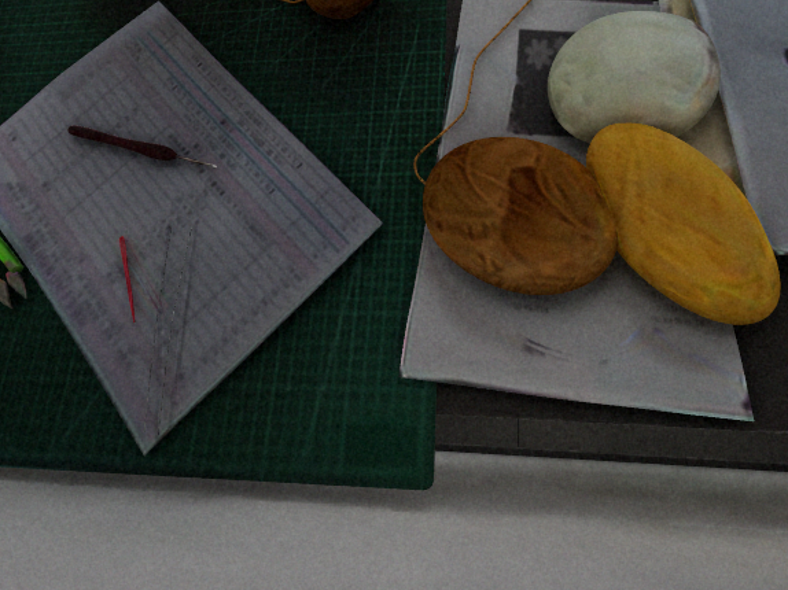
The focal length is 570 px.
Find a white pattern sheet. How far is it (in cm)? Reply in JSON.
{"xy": [262, 235], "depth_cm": 40.4}
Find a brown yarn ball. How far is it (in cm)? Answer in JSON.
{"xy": [540, 229], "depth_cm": 33.0}
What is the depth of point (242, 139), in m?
0.43
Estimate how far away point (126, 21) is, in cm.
49.3
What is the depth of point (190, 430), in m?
0.37
